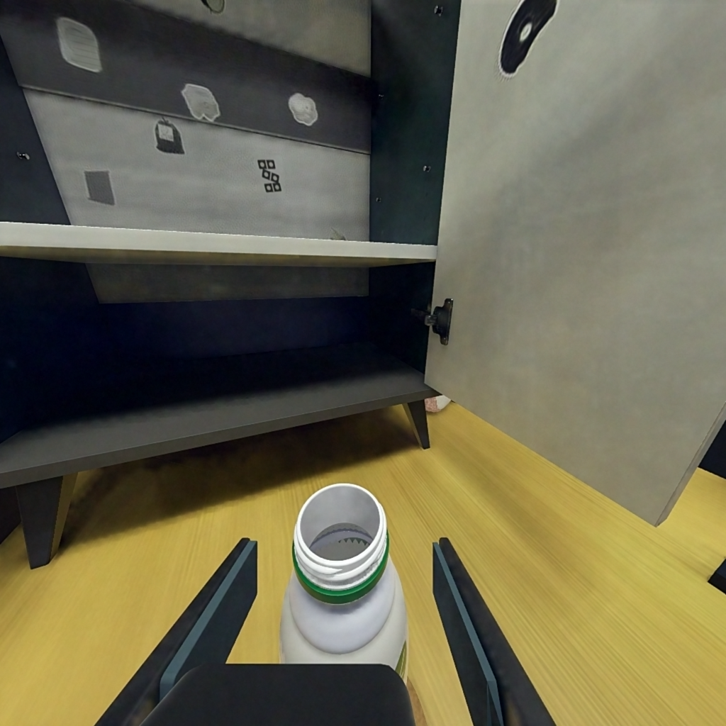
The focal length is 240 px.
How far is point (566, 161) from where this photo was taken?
18.3 centimetres

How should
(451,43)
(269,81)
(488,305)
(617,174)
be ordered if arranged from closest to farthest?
(617,174)
(488,305)
(451,43)
(269,81)

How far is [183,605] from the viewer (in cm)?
23.1

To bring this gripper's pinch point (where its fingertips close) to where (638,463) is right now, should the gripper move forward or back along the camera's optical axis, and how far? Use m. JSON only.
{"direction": "forward", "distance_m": 0.072}

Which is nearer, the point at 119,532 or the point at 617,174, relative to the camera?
the point at 617,174

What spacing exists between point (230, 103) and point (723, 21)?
0.565m

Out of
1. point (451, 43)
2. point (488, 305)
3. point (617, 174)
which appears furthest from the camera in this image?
point (451, 43)

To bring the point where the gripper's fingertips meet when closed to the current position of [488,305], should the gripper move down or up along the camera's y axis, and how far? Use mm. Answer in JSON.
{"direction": "up", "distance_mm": 144}

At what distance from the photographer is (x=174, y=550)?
0.910 ft

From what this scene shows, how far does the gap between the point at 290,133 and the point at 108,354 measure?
1.722 feet

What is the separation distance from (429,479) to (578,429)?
22.9 cm

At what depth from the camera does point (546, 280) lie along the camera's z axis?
206mm

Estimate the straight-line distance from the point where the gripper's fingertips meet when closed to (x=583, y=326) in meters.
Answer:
0.228

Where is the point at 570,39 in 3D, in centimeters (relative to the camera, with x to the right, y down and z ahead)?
(14.8, -23.1, 17.2)

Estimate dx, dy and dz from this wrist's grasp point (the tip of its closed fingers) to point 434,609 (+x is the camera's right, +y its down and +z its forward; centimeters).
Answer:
(7.5, 15.3, 13.2)

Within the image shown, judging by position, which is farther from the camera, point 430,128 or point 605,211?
point 430,128

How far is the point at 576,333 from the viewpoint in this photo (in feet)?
0.629

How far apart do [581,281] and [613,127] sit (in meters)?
0.096

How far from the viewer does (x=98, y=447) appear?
0.804ft

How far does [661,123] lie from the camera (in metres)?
0.141

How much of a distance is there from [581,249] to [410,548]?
0.335 metres

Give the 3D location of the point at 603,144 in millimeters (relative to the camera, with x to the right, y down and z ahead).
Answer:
(163, -148, 163)

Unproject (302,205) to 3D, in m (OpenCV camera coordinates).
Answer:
(-0.125, -0.326, 0.498)

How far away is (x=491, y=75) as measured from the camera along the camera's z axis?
22.6cm

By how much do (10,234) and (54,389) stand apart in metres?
0.237

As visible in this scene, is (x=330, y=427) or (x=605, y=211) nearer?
(x=605, y=211)

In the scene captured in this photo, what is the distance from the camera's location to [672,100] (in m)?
0.136
